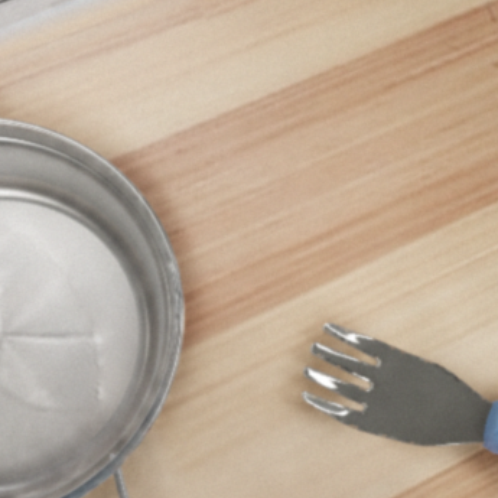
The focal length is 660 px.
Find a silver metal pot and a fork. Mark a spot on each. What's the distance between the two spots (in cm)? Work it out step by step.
Silver metal pot: pixel (54, 305), depth ≈ 18.3 cm
Fork: pixel (410, 381), depth ≈ 18.3 cm
Difference across the image ≈ 10.1 cm
Depth difference = 18.3 - 18.3 = 0.0 cm
Straight-line distance = sqrt(difference across the image^2 + depth difference^2) = sqrt(10.1^2 + 0.0^2) = 10.1 cm
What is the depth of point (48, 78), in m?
0.201
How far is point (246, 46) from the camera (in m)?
0.207
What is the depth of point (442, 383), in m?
0.182
